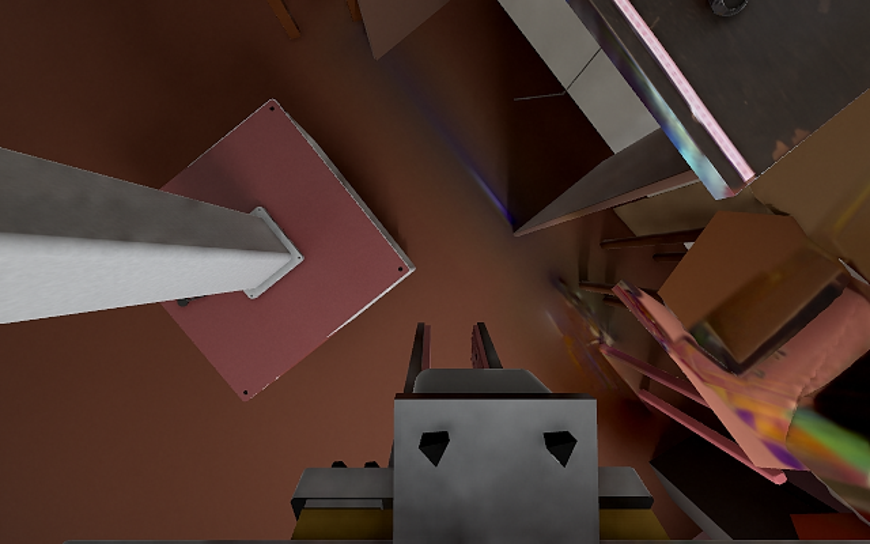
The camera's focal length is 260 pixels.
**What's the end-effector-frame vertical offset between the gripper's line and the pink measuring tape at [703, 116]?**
I'd say 0.129 m up.

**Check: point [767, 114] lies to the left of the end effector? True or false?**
false

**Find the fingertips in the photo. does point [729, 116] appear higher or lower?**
Point [729, 116] is higher in the photo.

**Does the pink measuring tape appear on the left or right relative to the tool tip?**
Going by the photo, right.

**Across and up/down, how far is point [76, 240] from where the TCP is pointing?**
Translate 0.380 m left and 0.012 m up.

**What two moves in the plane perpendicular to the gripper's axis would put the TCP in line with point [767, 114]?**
You'd move 0.326 m right and 0.131 m up.

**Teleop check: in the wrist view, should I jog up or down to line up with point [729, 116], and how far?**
0.130 m up in the tool frame.

